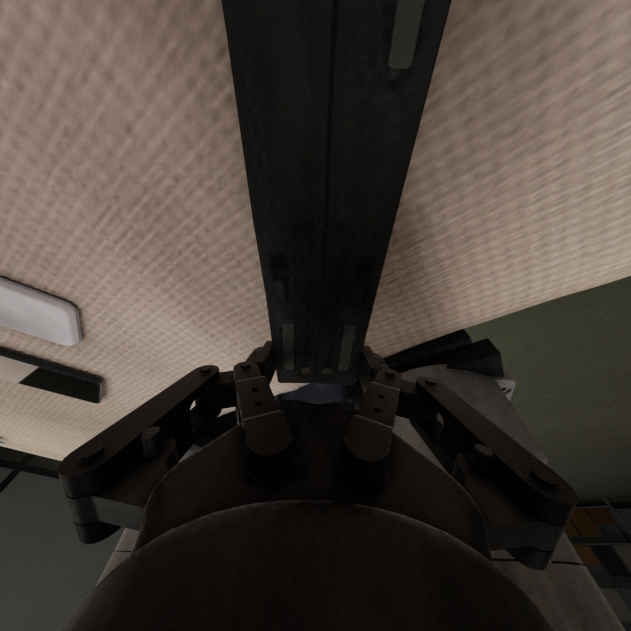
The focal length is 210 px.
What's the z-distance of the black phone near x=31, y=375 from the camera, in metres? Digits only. 0.274
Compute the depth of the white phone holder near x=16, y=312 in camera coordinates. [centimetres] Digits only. 20.2
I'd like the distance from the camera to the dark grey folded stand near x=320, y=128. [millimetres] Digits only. 70
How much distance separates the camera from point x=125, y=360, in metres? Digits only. 0.264
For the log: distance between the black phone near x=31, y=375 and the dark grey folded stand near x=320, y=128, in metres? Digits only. 0.453
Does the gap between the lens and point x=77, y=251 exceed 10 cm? Yes
